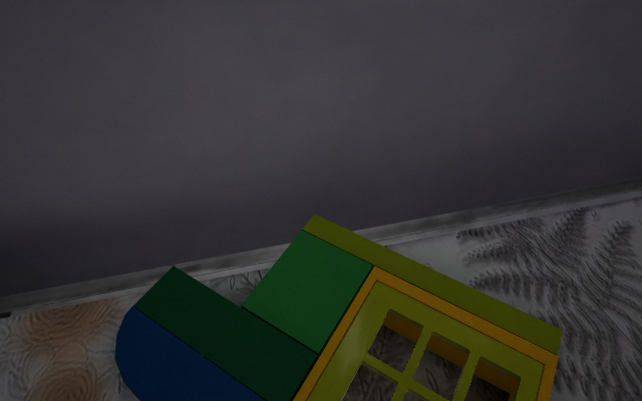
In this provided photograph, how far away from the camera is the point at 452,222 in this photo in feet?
0.816

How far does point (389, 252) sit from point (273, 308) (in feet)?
0.158

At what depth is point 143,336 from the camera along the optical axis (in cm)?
12.8

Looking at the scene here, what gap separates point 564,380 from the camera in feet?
0.481

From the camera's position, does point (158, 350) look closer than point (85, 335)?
Yes

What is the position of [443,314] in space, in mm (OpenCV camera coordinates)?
(42, 39, 132)

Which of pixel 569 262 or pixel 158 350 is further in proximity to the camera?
pixel 569 262

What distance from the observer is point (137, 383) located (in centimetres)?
11.9

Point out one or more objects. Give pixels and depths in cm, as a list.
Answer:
- olive-yellow toy strip (545, 338): 12.5 cm
- dark green toy brick (229, 342): 12.7 cm

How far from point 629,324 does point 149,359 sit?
185 millimetres

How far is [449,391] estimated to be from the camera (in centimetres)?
14.5

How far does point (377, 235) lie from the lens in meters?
0.243

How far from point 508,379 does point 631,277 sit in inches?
3.42

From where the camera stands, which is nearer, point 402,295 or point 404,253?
point 402,295

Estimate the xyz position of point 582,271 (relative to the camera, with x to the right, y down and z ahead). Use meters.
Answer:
(0.119, 0.032, 0.177)

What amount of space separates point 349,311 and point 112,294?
0.399ft

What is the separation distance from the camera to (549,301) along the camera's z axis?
16.8 cm

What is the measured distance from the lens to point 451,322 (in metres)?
0.130
